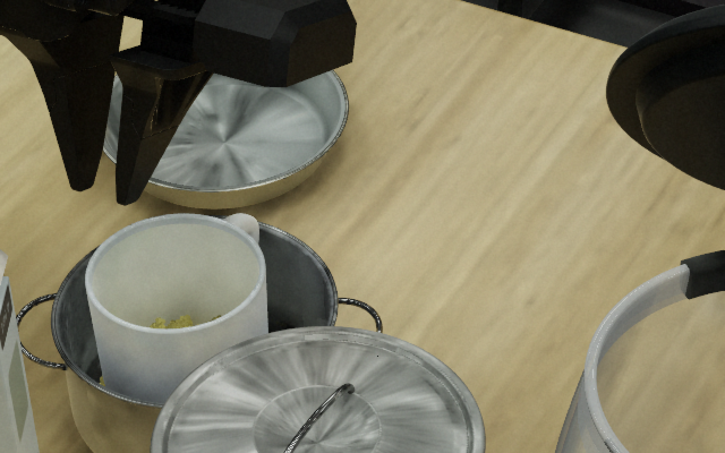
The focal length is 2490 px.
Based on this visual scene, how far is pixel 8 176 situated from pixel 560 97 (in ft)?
0.891

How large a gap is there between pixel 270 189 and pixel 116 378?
0.178m

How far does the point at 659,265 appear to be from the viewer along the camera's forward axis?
3.693ft

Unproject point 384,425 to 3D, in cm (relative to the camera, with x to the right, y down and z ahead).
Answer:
(0.8, 7.2, 89.6)

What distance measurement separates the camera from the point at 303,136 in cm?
120.5

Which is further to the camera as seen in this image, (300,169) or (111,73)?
(300,169)

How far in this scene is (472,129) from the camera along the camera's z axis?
1206mm

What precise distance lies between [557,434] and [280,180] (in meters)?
0.196

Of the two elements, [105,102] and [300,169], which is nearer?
[105,102]

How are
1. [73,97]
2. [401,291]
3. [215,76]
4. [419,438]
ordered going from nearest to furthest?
[419,438] < [73,97] < [401,291] < [215,76]

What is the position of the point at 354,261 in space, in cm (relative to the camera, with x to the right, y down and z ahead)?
(-0.4, 1.6, 113.6)

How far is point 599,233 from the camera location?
3.753ft

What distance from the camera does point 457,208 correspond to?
1161mm

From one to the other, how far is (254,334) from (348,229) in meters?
0.160

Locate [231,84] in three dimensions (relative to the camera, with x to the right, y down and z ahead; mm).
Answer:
(-65, -71, 1239)

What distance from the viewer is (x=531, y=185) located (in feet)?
3.846

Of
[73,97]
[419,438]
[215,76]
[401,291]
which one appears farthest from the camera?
[215,76]

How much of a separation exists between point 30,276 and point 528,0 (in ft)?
1.178

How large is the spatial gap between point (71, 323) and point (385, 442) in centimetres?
21.4

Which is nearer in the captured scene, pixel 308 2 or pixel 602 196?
pixel 308 2

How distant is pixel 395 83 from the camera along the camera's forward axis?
1237 mm

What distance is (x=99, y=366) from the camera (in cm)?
108.4

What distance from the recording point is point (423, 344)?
3.581 ft
